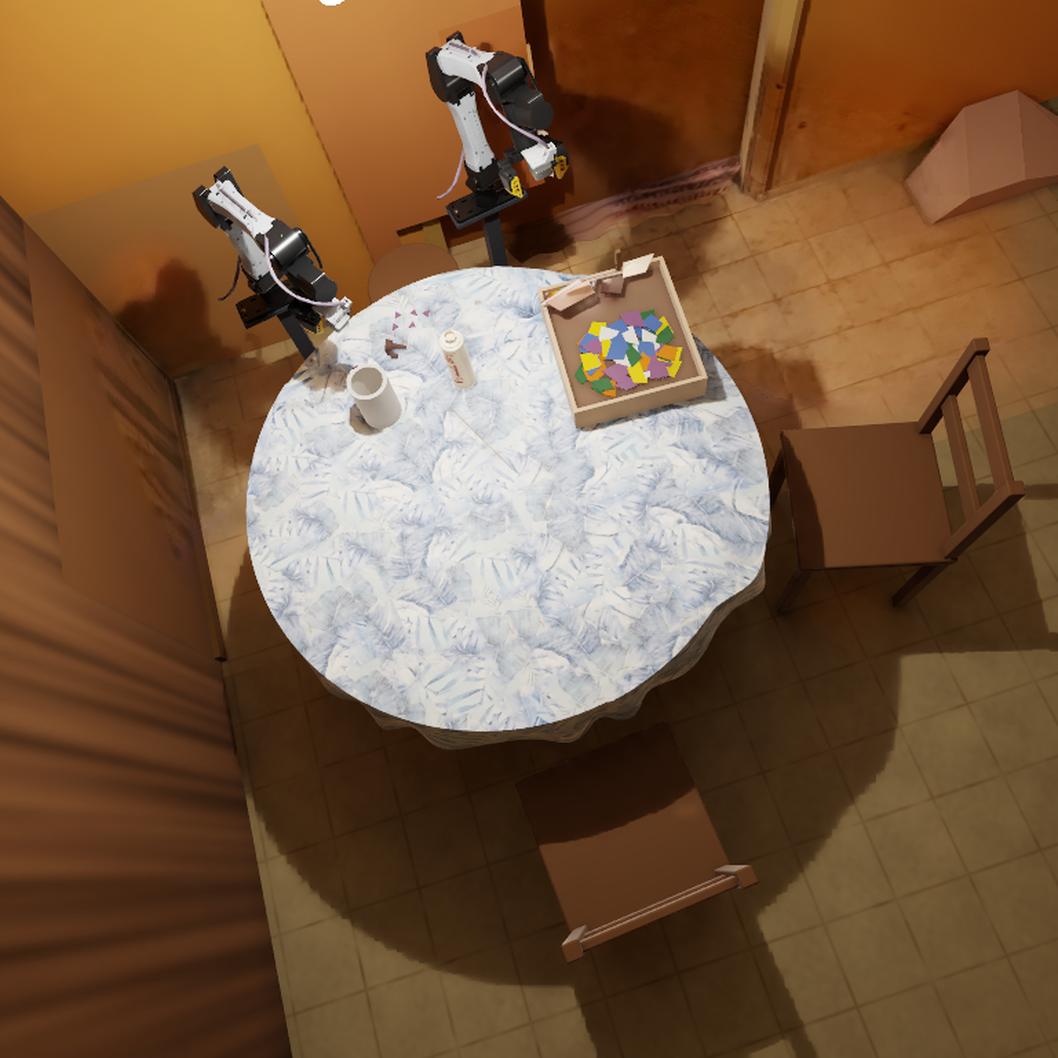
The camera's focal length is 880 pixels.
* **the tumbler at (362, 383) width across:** 0.1 m.
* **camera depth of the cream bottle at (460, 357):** 2.1 m.
